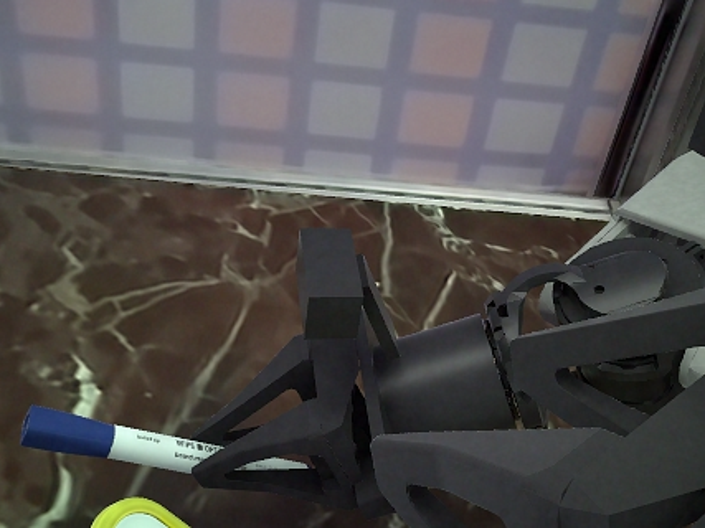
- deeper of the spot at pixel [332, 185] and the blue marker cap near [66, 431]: The spot at pixel [332, 185]
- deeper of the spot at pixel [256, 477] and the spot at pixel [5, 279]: The spot at pixel [5, 279]
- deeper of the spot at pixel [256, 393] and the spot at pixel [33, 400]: The spot at pixel [33, 400]
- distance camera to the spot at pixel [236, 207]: 0.736 metres
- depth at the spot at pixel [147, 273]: 0.671 metres
